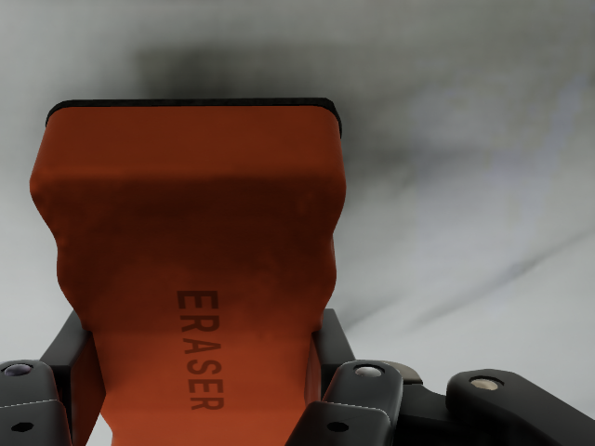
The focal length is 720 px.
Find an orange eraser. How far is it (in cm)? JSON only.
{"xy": [240, 269], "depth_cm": 13.7}
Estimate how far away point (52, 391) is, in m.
0.116
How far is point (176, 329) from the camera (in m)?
0.152
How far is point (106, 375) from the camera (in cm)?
16.5
